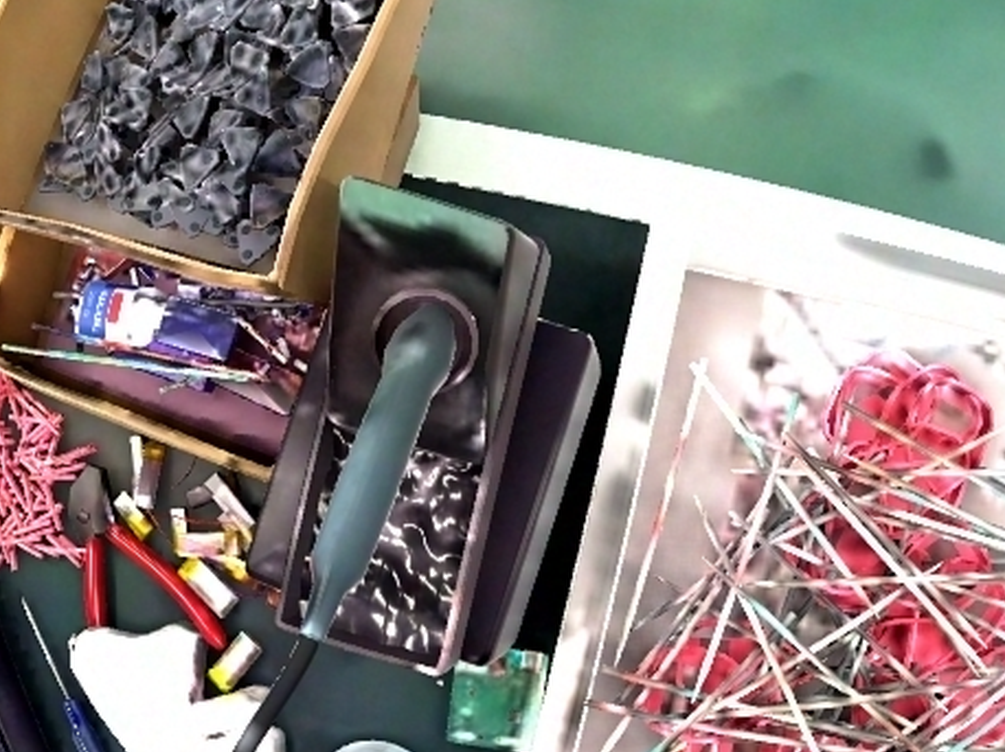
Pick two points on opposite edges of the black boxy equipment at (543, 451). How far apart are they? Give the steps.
Actual size ≈ 13.3 cm
Endpoints: (495, 659), (572, 329)
Apparent size = √((572 − 495)² + (659 − 329)²) = 339 px
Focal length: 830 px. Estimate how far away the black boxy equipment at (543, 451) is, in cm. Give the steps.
Depth = focal length × actual size ÷ apparent size = 830 × 13.3 ÷ 339 = 32.6 cm
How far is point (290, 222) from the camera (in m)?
0.288
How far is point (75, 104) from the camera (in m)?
0.348
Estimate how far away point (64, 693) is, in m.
0.377
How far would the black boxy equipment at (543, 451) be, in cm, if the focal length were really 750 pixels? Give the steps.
Depth = focal length × actual size ÷ apparent size = 750 × 13.3 ÷ 339 = 29.4 cm
